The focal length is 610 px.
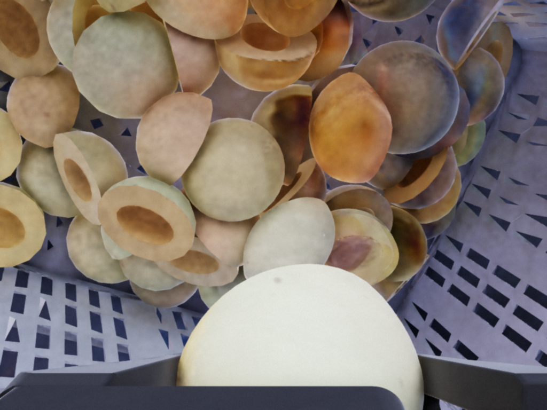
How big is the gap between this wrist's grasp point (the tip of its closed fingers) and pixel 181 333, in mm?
297

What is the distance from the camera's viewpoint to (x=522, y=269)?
0.469 m

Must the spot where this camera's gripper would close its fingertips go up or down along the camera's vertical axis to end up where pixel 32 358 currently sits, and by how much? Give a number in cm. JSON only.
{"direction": "down", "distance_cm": 3.7}

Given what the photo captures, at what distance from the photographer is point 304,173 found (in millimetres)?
399

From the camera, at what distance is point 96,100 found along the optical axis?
0.345 meters

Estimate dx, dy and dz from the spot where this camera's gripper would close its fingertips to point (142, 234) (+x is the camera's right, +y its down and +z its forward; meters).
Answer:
(-0.086, -0.034, 0.184)

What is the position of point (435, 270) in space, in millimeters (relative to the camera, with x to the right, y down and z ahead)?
(147, 59, 554)

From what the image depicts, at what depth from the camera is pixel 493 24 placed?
0.482 m

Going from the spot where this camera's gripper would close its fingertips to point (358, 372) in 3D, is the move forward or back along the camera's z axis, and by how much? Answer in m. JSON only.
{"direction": "back", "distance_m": 0.040}

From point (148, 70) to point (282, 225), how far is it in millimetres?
118

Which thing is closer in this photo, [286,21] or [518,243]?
[286,21]

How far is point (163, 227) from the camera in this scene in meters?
0.367

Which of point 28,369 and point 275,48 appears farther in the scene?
point 275,48

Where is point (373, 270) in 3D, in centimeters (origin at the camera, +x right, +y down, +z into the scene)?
(6.9, 4.6, 42.3)

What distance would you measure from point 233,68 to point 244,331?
23.1cm

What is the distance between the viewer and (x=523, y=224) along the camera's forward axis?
48.2 cm

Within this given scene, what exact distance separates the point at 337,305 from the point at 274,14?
217 millimetres

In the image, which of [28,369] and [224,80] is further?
[224,80]

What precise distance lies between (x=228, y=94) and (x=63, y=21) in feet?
0.505

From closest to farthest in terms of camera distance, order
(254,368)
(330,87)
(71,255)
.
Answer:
(254,368)
(330,87)
(71,255)

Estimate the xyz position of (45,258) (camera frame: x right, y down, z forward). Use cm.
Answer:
(-17.3, 4.0, 46.3)

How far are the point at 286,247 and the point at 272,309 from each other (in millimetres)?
216

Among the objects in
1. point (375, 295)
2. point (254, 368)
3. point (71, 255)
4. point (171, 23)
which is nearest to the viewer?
point (254, 368)

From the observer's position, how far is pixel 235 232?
36.8 cm

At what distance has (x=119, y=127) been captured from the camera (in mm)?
450

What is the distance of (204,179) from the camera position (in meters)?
0.342

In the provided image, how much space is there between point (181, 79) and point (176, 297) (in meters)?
0.185
